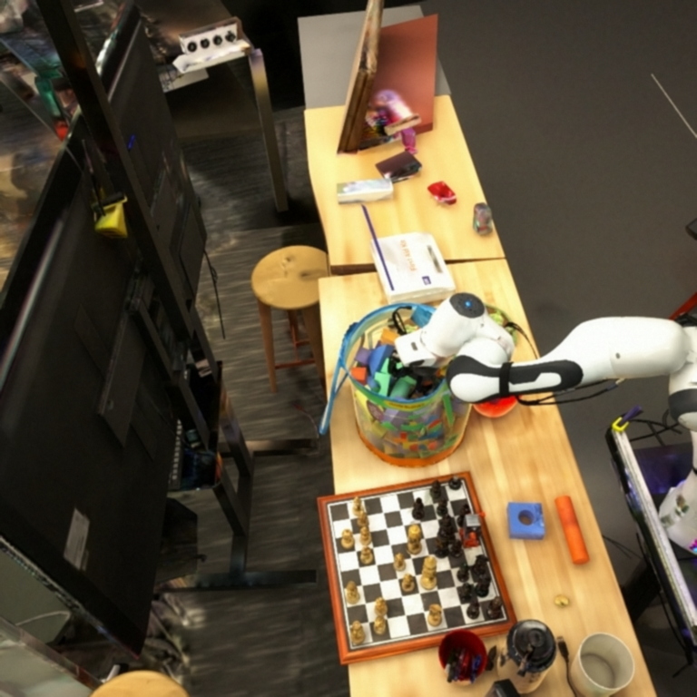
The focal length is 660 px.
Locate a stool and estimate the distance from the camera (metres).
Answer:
(288,269), 2.586 metres

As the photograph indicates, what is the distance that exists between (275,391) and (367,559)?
63.13 inches

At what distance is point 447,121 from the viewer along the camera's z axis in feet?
8.498

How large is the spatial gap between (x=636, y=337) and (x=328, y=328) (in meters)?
0.991

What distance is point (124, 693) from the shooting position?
1658 millimetres

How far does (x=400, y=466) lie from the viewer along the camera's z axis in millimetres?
1644

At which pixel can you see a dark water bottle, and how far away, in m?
(513, 669), 1.223 m

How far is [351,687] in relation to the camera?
4.392ft

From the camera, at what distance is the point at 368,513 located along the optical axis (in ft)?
5.094

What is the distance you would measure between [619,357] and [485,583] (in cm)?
55.4

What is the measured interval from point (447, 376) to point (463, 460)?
43.2 centimetres

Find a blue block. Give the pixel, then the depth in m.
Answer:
(535, 513), 1.511 m

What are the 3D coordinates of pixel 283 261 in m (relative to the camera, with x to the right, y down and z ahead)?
(-0.255, -0.341, 2.614)

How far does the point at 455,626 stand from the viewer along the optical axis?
1381 millimetres

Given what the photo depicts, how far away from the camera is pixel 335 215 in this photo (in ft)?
7.453

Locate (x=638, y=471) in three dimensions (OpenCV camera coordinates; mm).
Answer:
(743, 315, 1702)

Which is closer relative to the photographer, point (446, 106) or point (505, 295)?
point (505, 295)

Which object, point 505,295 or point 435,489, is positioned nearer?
point 435,489

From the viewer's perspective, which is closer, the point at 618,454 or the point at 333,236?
the point at 618,454

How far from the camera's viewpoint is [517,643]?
1.177m
